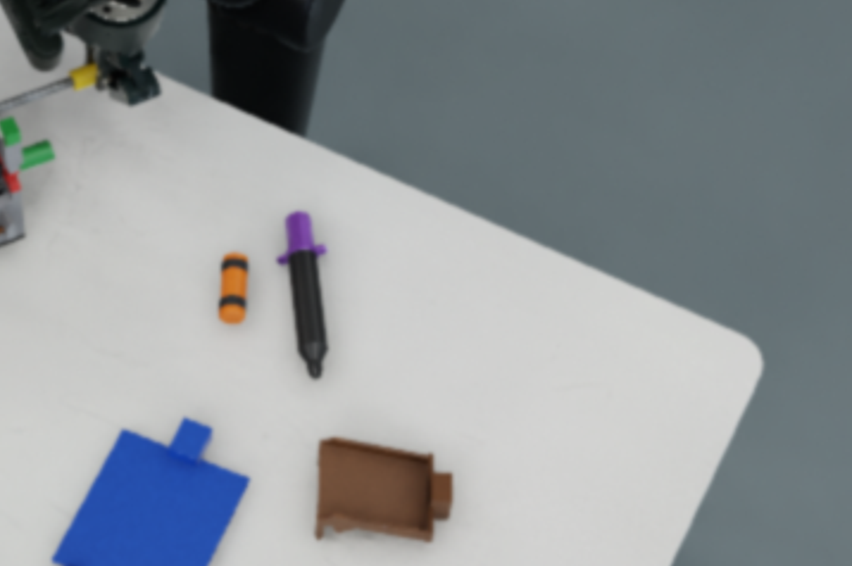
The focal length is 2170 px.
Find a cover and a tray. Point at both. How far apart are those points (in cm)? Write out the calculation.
Cover: pixel (141, 505), depth ≈ 161.9 cm
Tray: pixel (401, 507), depth ≈ 162.5 cm
Difference across the image ≈ 19.3 cm
Depth difference = 162.5 - 161.9 = 0.6 cm
Distance = √(difference across the image² + depth difference²) = √(19.3² + 0.6²) = 19.3 cm
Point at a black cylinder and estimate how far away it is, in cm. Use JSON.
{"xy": [303, 236], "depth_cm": 176.1}
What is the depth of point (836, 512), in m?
2.505
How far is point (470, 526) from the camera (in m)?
1.638
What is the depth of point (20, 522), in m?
1.611
